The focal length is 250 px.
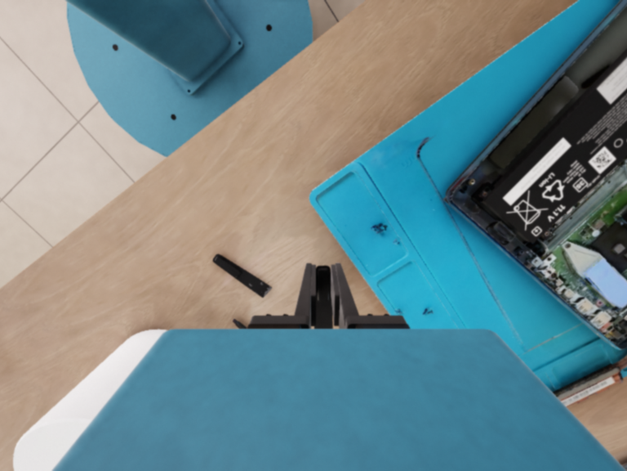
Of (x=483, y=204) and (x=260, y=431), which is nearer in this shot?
(x=260, y=431)

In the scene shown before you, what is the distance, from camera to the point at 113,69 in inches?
23.96

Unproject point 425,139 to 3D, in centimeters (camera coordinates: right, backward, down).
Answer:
(9.3, -20.7, -7.9)

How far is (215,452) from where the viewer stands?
62 millimetres

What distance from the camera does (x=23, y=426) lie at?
0.297 meters

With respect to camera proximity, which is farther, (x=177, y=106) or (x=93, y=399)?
(x=177, y=106)

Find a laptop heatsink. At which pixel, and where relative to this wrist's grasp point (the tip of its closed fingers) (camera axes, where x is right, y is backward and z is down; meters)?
(569, 392), offset (0.258, -0.068, 0.131)

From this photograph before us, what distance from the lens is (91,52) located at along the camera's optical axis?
0.600m

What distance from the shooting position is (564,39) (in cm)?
18.7

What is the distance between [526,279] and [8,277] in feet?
5.503

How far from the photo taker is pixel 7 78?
872 millimetres

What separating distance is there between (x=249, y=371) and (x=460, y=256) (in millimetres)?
218

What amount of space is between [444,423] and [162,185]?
245 millimetres

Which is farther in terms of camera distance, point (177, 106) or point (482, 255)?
point (177, 106)

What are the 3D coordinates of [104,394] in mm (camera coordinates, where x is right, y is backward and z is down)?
(-149, -185, 114)

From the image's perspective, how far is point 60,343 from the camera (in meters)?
0.266

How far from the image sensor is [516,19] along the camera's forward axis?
0.186 m

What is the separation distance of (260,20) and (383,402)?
74.7 cm
